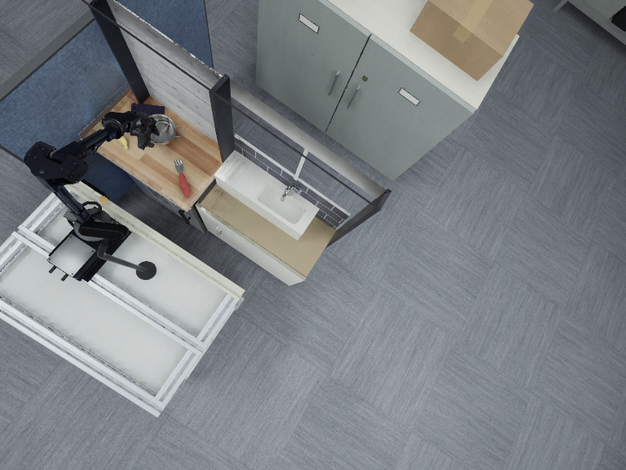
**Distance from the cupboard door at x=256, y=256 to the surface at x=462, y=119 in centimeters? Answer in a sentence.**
The real-world distance between the surface at x=462, y=119 and the cupboard door at x=256, y=256 is approximately 95 centimeters.

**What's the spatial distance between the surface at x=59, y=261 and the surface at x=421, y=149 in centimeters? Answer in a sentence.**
The estimated distance from the surface at x=421, y=149 to the surface at x=59, y=261 is 138 centimeters.

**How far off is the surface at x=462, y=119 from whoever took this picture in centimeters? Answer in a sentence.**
The surface at x=462, y=119 lies at roughly 122 centimeters from the camera.

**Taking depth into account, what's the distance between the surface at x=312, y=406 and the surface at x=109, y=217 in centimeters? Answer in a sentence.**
A string stretched from the surface at x=312, y=406 to the surface at x=109, y=217 would measure 118 centimeters.

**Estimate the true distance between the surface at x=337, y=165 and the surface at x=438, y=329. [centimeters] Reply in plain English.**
Straight-line distance, the surface at x=337, y=165 to the surface at x=438, y=329: 127 centimeters.

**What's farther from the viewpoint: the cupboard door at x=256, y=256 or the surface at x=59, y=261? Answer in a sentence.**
Of the cupboard door at x=256, y=256 and the surface at x=59, y=261, the more remote from the camera is the cupboard door at x=256, y=256.

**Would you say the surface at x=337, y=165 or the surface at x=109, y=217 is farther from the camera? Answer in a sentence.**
Of the two, the surface at x=337, y=165 and the surface at x=109, y=217, the farther is the surface at x=109, y=217.

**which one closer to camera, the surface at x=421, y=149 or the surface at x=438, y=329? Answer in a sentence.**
Of the surface at x=421, y=149 and the surface at x=438, y=329, nearest the camera position is the surface at x=421, y=149.

